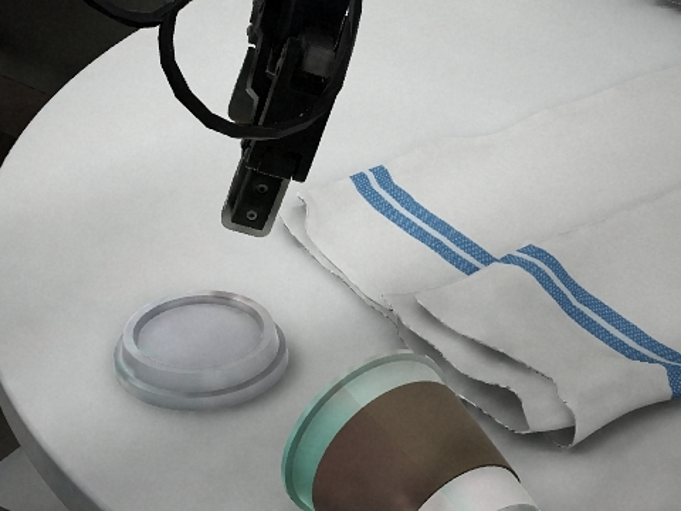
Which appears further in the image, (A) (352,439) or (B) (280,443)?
(B) (280,443)

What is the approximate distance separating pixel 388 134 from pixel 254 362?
27.7 cm

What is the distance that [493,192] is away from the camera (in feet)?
3.52

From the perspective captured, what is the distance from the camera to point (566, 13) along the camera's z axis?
51.03 inches

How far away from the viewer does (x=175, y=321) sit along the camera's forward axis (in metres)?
0.95

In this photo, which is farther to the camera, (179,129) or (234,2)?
(234,2)

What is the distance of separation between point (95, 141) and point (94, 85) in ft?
0.26

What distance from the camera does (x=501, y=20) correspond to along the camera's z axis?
128.9cm

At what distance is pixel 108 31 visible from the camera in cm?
253.4

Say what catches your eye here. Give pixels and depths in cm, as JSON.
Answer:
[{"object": "blue-striped cloth", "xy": [623, 244], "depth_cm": 101.1}]

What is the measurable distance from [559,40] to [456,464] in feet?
1.85

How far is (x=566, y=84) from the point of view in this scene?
1.20 meters

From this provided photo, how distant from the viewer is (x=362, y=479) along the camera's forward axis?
2.512 ft

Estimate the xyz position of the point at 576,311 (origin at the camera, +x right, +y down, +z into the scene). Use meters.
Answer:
(0.122, 0.029, 0.956)

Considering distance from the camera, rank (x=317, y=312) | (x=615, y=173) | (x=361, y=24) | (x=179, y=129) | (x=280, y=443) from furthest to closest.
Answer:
(x=361, y=24) > (x=179, y=129) > (x=615, y=173) > (x=317, y=312) > (x=280, y=443)

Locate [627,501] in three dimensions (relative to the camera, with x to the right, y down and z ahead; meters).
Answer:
(0.130, 0.111, 0.838)

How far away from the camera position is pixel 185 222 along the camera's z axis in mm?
1065

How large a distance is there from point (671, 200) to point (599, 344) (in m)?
0.15
